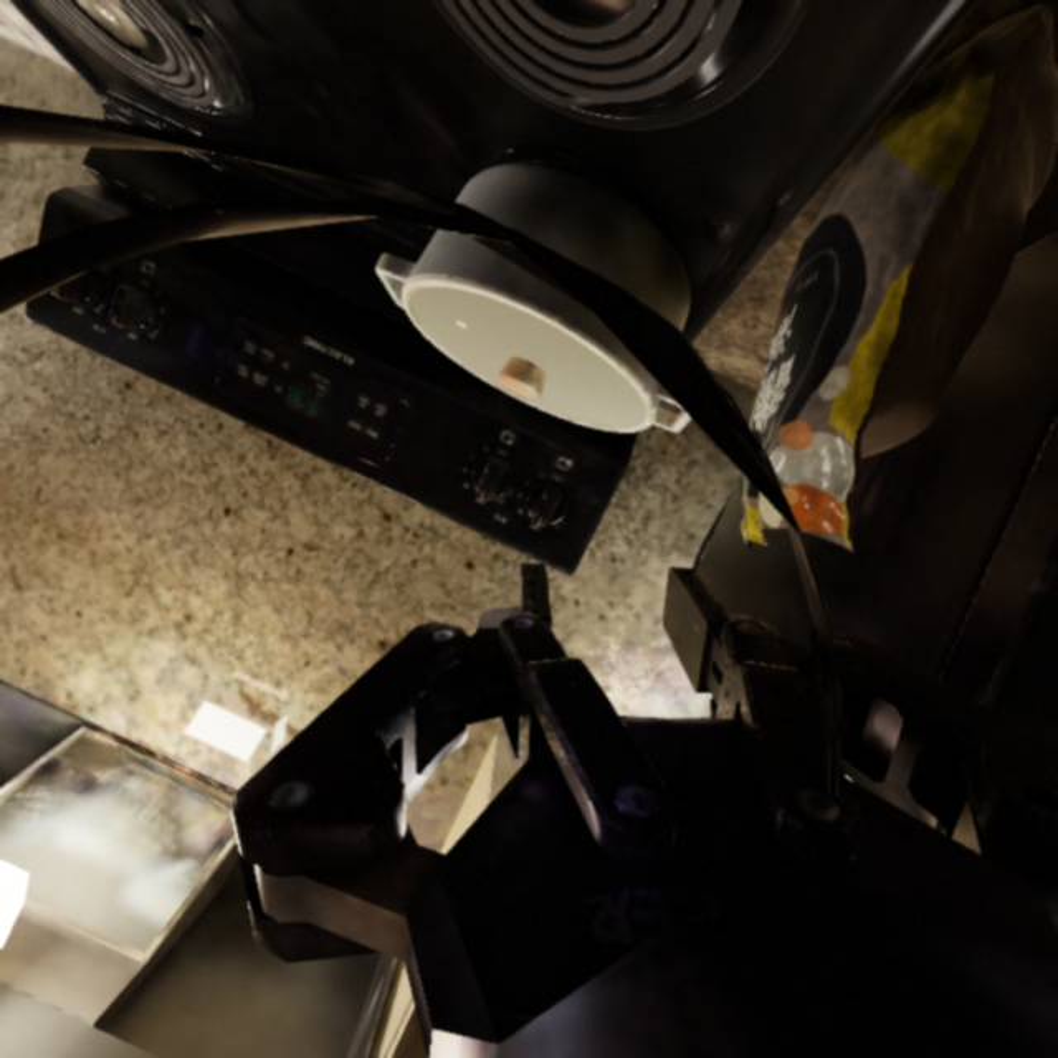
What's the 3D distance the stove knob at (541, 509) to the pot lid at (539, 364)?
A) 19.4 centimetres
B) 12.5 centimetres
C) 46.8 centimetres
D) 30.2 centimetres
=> A)
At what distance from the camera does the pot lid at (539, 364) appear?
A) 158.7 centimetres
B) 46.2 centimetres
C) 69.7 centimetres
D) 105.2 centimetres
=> B)
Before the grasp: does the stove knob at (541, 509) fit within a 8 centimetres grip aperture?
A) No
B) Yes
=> B)
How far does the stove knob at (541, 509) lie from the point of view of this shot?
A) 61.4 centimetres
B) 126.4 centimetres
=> A)
